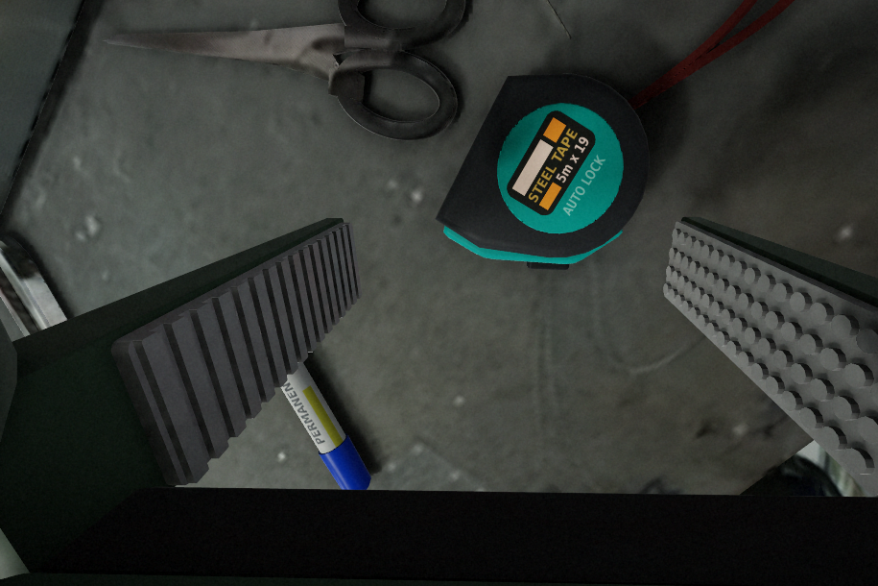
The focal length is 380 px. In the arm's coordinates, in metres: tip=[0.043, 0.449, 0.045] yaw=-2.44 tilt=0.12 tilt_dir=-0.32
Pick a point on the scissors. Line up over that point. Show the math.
Scissors: pixel (302, 46)
Going straight down, the gripper lands at: (513, 231)
Offset right in the image ≈ -0.098 m
Offset up in the image ≈ 0.080 m
Image right, in the arm's axes = (cos(yaw), sin(yaw)) = (cos(-2.44), sin(-2.44)) = (-0.764, -0.645)
Image up, in the arm's axes = (-sin(yaw), cos(yaw)) = (0.645, -0.764)
Move = offset right * image right + offset up * image up = -0.098 * (-0.764, -0.645) + 0.080 * (0.645, -0.764) = (0.126, 0.002) m
New position = tip + move = (0.043, 0.449) + (0.126, 0.002) = (0.169, 0.451) m
Length of the move = sqrt(0.126^2 + 0.002^2) = 0.126 m
Lined up before moving (within 0.02 m)? 0.126 >= 0.02, so no
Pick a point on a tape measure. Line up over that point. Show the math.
Tape measure: pixel (526, 195)
Going straight down, the gripper lands at: (513, 231)
Offset right in the image ≈ 0.006 m
Offset up in the image ≈ 0.015 m
Image right, in the arm's axes = (cos(yaw), sin(yaw)) = (cos(-2.44), sin(-2.44)) = (-0.764, -0.645)
Image up, in the arm's axes = (-sin(yaw), cos(yaw)) = (0.645, -0.764)
Move = offset right * image right + offset up * image up = 0.006 * (-0.764, -0.645) + 0.015 * (0.645, -0.764) = (0.005, -0.015) m
New position = tip + move = (0.043, 0.449) + (0.005, -0.015) = (0.048, 0.434) m
Length of the move = sqrt(0.005^2 + (-0.015)^2) = 0.016 m
Lined up before moving (within 0.02 m)? 0.016 < 0.02, so yes
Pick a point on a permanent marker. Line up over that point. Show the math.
Permanent marker: pixel (325, 431)
Going straight down, the gripper lands at: (513, 231)
Offset right in the image ≈ -0.105 m
Offset up in the image ≈ -0.115 m
Image right, in the arm's axes = (cos(yaw), sin(yaw)) = (cos(-2.44), sin(-2.44)) = (-0.764, -0.645)
Image up, in the arm's axes = (-sin(yaw), cos(yaw)) = (0.645, -0.764)
Move = offset right * image right + offset up * image up = -0.105 * (-0.764, -0.645) + (-0.115) * (0.645, -0.764) = (0.006, 0.156) m
New position = tip + move = (0.043, 0.449) + (0.006, 0.156) = (0.049, 0.605) m
Length of the move = sqrt(0.006^2 + 0.156^2) = 0.156 m
Lined up before moving (within 0.02 m)? 0.156 >= 0.02, so no
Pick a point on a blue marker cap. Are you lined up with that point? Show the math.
Blue marker cap: pixel (347, 477)
Going straight down, the gripper lands at: (513, 231)
Offset right in the image ≈ -0.094 m
Offset up in the image ≈ -0.144 m
Image right, in the arm's axes = (cos(yaw), sin(yaw)) = (cos(-2.44), sin(-2.44)) = (-0.764, -0.645)
Image up, in the arm's axes = (-sin(yaw), cos(yaw)) = (0.645, -0.764)
Move = offset right * image right + offset up * image up = -0.094 * (-0.764, -0.645) + (-0.144) * (0.645, -0.764) = (-0.021, 0.171) m
New position = tip + move = (0.043, 0.449) + (-0.021, 0.171) = (0.022, 0.620) m
Length of the move = sqrt((-0.021)^2 + 0.171^2) = 0.172 m
Lined up (within 0.02 m)? 0.172 >= 0.02, so no
